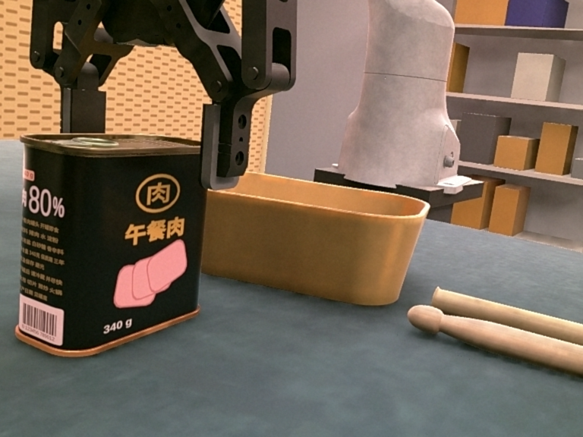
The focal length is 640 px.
Query: Roughly how far is the wooden drumstick located at (436, 322) from the tan container located at (272, 244) in the actual scene in cm?
Result: 11.0 cm
Query: Find which of the black tin can located at (100, 202) and the wooden drumstick located at (436, 322) lies farther from the camera.
Result: The wooden drumstick
Query: What is the distance between the camera and the spot at pixel (582, 256) in cm?
Result: 59.7 cm
Query: i need the depth for the tan container located at (272, 244)
(Unit: cm)
Result: 38.9 cm
Query: From where this photo was taken, how far away is the spot at pixel (177, 382) in cm?
Result: 26.2 cm
